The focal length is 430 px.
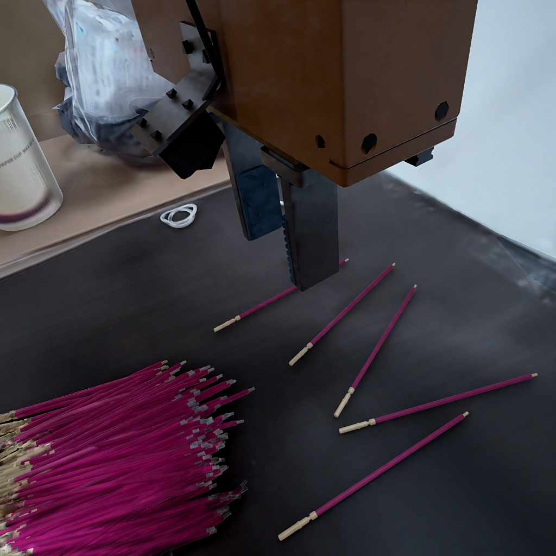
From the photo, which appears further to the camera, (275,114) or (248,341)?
(248,341)

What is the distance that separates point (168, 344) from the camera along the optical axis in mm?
230

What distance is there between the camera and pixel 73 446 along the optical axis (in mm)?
180

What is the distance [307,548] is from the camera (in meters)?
0.15

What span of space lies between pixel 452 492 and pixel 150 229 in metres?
0.25

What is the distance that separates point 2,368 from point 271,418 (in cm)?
15.4

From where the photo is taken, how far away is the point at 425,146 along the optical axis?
0.12 meters

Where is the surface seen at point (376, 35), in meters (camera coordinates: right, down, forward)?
(0.022, -0.054, 0.096)

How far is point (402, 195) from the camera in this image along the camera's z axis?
30.4 centimetres

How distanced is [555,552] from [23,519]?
0.19 meters

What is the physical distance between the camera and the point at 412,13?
0.10 m

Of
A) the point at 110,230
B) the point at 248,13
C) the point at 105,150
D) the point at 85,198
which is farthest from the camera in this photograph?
the point at 105,150

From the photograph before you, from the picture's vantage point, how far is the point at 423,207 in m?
0.29

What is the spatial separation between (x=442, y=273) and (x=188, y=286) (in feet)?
0.49

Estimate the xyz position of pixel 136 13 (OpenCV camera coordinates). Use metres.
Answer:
(-0.067, -0.124, 0.201)

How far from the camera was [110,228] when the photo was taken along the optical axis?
319 mm

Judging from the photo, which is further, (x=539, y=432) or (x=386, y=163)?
(x=539, y=432)
